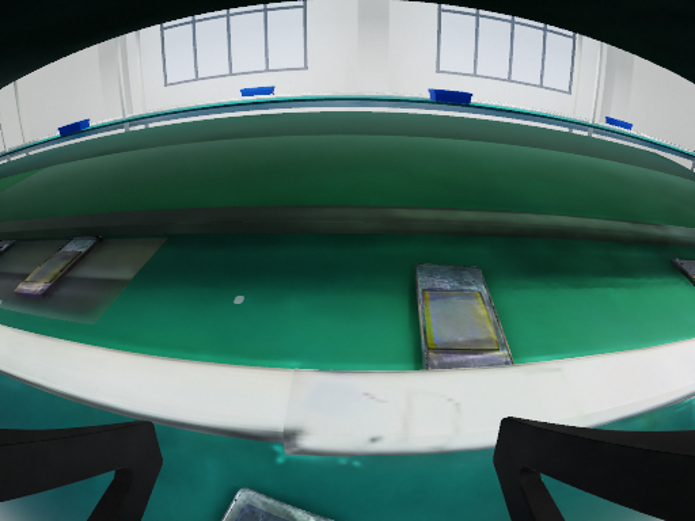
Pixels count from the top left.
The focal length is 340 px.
Please report the distance between the lens and the point at 615,215. (Unit: centimetres) No need to be exact. Return JSON.
Answer: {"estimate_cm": 57}
The point at 479,181 or the point at 236,508, farther from camera? Return JSON.
Answer: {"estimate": "point at 479,181"}
Camera distance of the point at 128,395? (Unit: centimetres) No need to be exact. Return JSON.
Answer: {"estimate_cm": 21}
What's the range from the camera to the point at 452,258? (Unit: centimetres) No need to be exact. Return JSON.
Answer: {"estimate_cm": 42}
Would the point at 132,201 be more than 30 cm from the camera in this shot? Return JSON.
Answer: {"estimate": true}
Tell me how far it is between the point at 479,181 and the point at 615,215. (Unit: centimetres) No need to be exact. Return JSON.
Answer: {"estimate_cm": 32}
Tell me the distance from the viewpoint to the point at 116,406. (Unit: centimetres) No need to be exact. Return JSON.
Answer: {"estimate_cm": 21}
